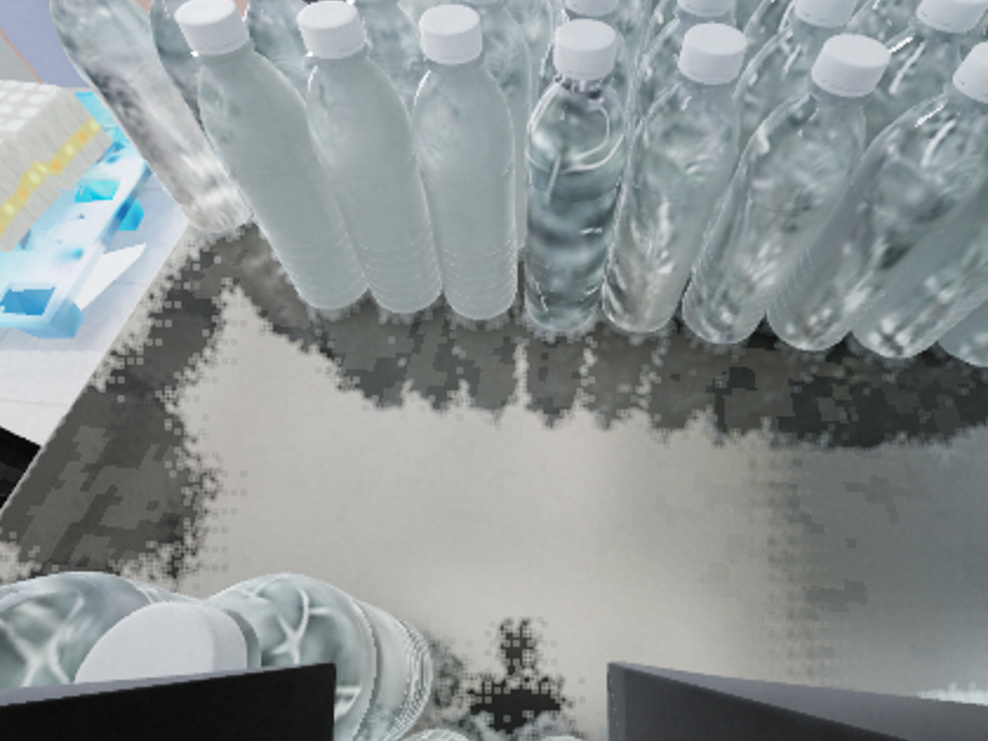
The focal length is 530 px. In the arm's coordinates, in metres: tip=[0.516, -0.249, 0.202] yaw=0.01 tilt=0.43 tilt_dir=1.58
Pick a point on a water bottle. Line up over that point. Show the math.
Water bottle: pixel (692, 135)
Going straight down, the gripper lands at: (509, 687)
Error right in the image ≈ 0.090 m
Error up in the image ≈ 0.228 m
Image right, in the arm's axes = (cos(yaw), sin(yaw)) = (cos(0.01), sin(0.01)) = (1.000, 0.010)
Image up, in the arm's axes = (-sin(yaw), cos(yaw)) = (-0.010, 1.000)
Move = error right × image right + error up × image up = 0.090 × (1.000, 0.010) + 0.228 × (-0.010, 1.000) = (0.088, 0.229) m
Target = tip + move = (0.516, -0.249) + (0.088, 0.229) = (0.604, -0.020) m
Distance to move = √(0.088² + 0.229²) = 0.245 m
Lined up to begin with (within 0.02 m)? 0.245 ≥ 0.02, so no
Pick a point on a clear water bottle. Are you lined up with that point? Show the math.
Clear water bottle: pixel (572, 116)
Going straight down, the gripper lands at: (509, 687)
Error right in the image ≈ 0.030 m
Error up in the image ≈ 0.233 m
Image right, in the arm's axes = (cos(yaw), sin(yaw)) = (cos(0.01), sin(0.01)) = (1.000, 0.010)
Image up, in the arm's axes = (-sin(yaw), cos(yaw)) = (-0.010, 1.000)
Move = error right × image right + error up × image up = 0.030 × (1.000, 0.010) + 0.233 × (-0.010, 1.000) = (0.028, 0.233) m
Target = tip + move = (0.516, -0.249) + (0.028, 0.233) = (0.544, -0.016) m
Distance to move = √(0.028² + 0.233²) = 0.235 m
Lined up (within 0.02 m)? 0.235 ≥ 0.02, so no
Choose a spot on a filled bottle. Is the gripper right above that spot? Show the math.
Filled bottle: pixel (960, 156)
Going straight down, the gripper lands at: (509, 687)
Error right in the image ≈ 0.215 m
Error up in the image ≈ 0.214 m
Image right, in the arm's axes = (cos(yaw), sin(yaw)) = (cos(0.01), sin(0.01)) = (1.000, 0.010)
Image up, in the arm's axes = (-sin(yaw), cos(yaw)) = (-0.010, 1.000)
Move = error right × image right + error up × image up = 0.215 × (1.000, 0.010) + 0.214 × (-0.010, 1.000) = (0.213, 0.216) m
Target = tip + move = (0.516, -0.249) + (0.213, 0.216) = (0.729, -0.033) m
Distance to move = √(0.213² + 0.216²) = 0.303 m
Lined up (within 0.02 m)? 0.303 ≥ 0.02, so no
